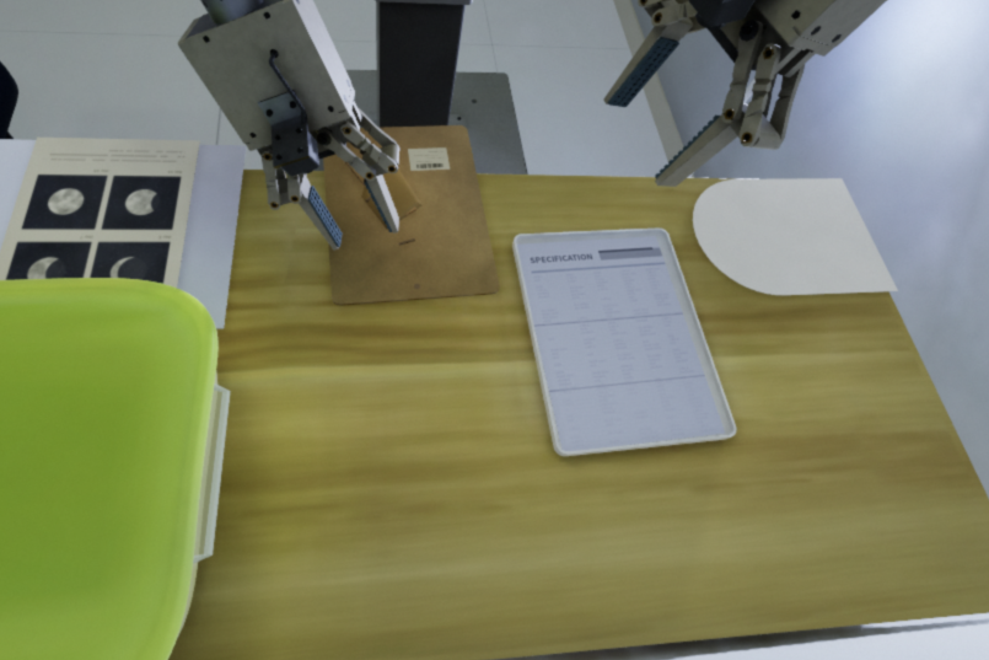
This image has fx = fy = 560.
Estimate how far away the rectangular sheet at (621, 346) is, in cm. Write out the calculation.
Real size ≈ 20.6 cm
Opposite edges: (597, 239), (643, 443)
Apparent size = √((643 - 597)² + (443 - 239)²) = 209 px
Depth = focal length × real size / apparent size = 560 × 20.6 / 209 = 55.2 cm
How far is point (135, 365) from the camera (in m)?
0.398
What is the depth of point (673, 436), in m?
0.488
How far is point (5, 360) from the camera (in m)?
0.390
